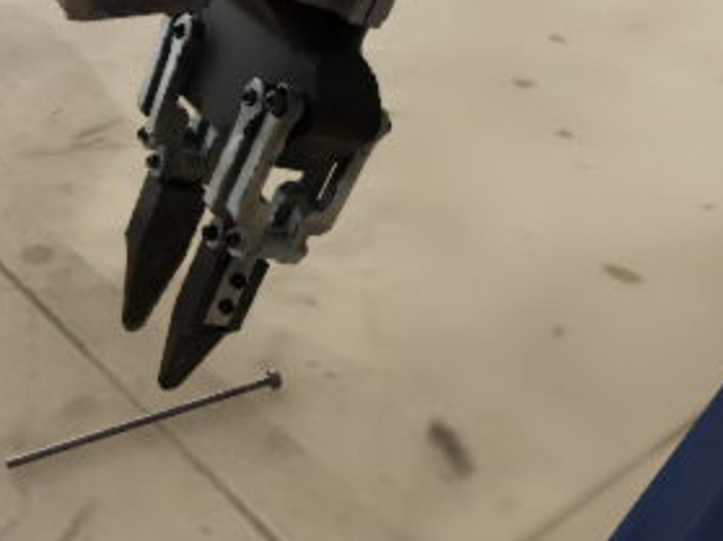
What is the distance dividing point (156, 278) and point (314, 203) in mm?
82

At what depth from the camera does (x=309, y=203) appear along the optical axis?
316 mm

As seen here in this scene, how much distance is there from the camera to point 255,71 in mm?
309

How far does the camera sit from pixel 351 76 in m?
0.297

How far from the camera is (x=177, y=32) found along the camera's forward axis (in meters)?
0.332

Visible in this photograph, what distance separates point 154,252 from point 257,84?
0.304ft

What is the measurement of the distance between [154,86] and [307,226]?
0.258ft

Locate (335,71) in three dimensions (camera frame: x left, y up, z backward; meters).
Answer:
(0.008, 0.055, -0.293)

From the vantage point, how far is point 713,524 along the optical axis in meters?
0.152

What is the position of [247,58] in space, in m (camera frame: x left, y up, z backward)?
(0.035, 0.064, -0.313)

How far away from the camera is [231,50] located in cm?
31.9

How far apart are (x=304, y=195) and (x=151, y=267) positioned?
74 millimetres

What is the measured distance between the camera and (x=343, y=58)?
0.975 ft

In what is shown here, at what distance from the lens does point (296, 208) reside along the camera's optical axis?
316 mm
